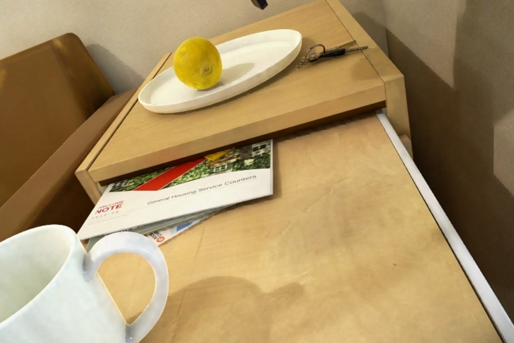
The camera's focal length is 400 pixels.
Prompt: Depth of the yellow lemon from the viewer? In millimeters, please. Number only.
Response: 545

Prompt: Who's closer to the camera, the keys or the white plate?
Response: keys

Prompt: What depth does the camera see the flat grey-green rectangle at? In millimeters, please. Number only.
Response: 390

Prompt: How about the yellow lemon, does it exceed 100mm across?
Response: No.

